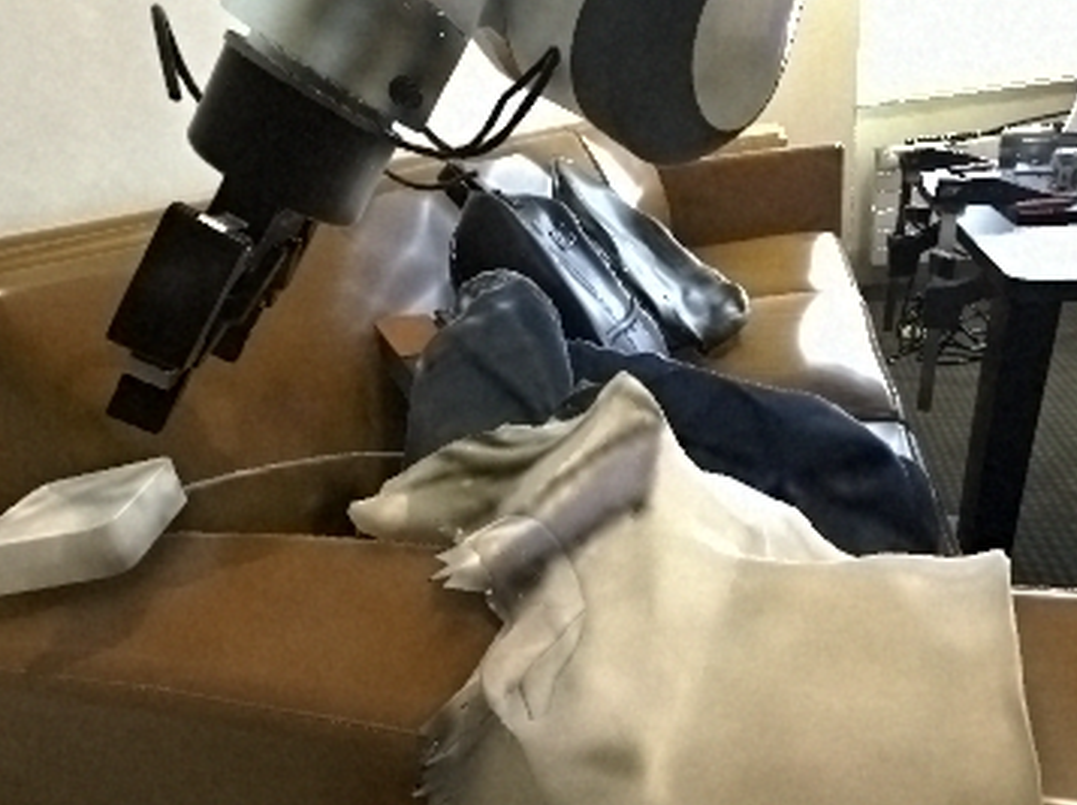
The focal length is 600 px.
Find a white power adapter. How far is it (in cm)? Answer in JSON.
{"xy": [31, 541], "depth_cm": 29.8}
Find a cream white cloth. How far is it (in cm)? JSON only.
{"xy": [659, 737], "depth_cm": 18.7}
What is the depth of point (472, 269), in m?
0.630
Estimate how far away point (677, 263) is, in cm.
123.1
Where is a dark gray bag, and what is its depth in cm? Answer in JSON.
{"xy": [641, 236], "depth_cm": 122.6}
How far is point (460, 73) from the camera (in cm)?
112.6
